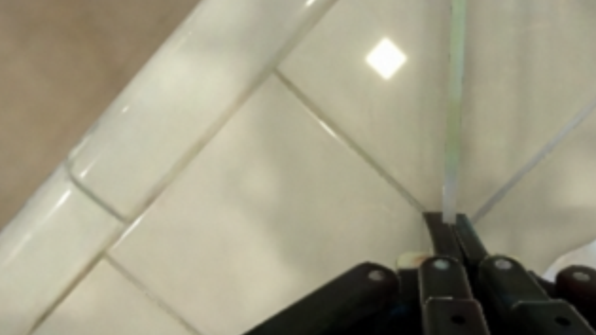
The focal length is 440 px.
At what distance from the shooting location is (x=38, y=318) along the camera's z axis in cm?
23.0

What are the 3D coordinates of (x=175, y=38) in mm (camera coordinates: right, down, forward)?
(-47, -55, 188)

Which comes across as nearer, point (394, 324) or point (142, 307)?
point (394, 324)

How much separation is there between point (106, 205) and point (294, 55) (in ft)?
0.34

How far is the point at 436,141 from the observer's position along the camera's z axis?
175 mm

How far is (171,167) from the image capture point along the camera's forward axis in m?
0.20

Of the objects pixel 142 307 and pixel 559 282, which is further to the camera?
pixel 142 307

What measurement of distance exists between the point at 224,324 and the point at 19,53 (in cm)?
125.6

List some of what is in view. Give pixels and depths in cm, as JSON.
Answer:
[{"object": "stirrer", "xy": [460, 36], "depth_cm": 13.4}]

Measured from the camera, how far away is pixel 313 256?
19.8cm

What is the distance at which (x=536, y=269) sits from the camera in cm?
18.0

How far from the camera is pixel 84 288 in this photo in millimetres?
222

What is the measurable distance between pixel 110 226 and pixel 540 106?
18.8 centimetres

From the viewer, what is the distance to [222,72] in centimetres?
18.4

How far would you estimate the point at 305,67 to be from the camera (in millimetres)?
178

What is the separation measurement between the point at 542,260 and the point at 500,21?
0.336 ft

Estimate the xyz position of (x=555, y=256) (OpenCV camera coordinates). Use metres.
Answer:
(0.112, 0.037, 0.177)
